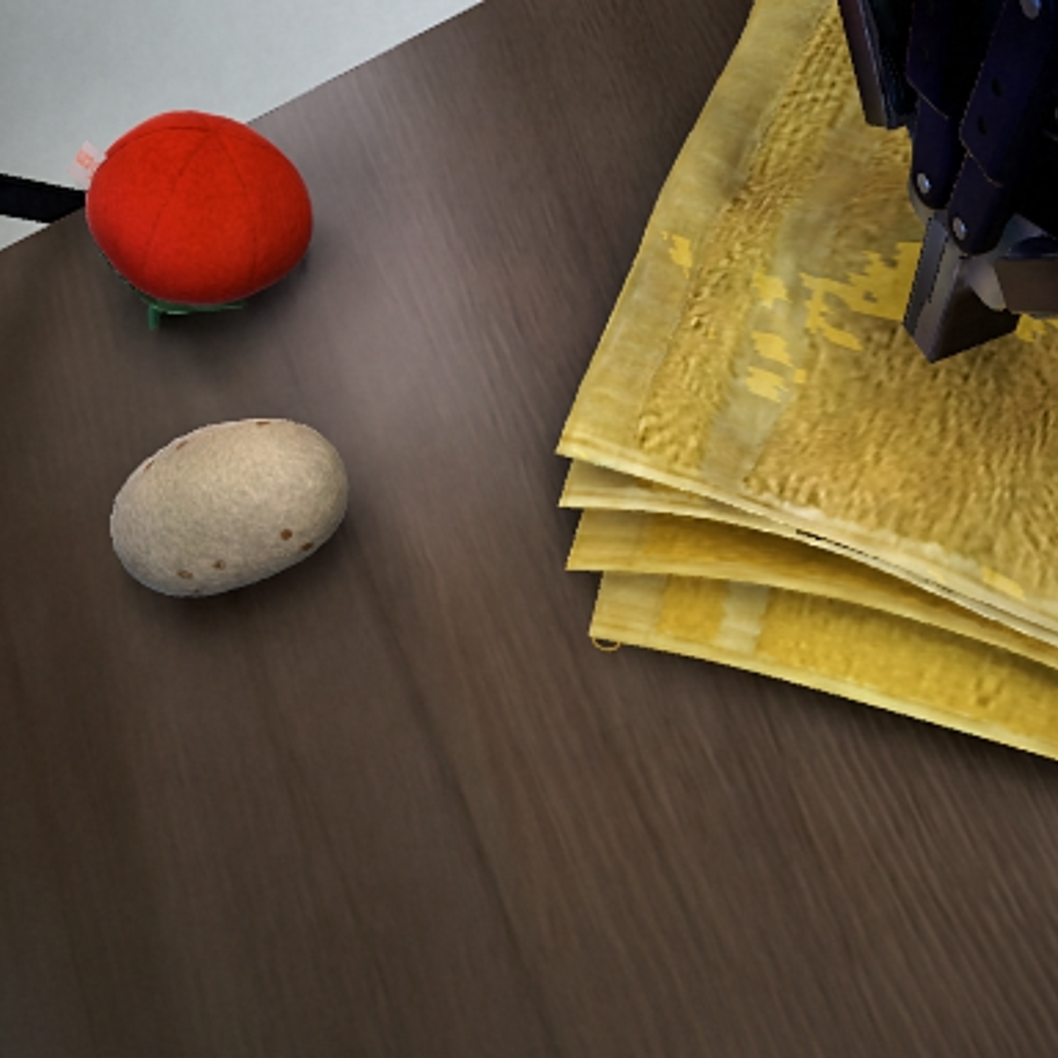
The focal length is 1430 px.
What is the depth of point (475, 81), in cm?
40.0
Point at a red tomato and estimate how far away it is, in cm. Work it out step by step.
Position in the image: (199, 232)
Edges: (96, 250), (299, 171)
Apparent size = sqrt((299 - 96)^2 + (250 - 171)^2) = 218 px
Actual size: about 5.6 cm
Depth = focal length * actual size / apparent size = 1430 * 5.6 / 218 = 36.7 cm
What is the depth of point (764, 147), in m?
0.34
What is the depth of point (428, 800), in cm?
32.2
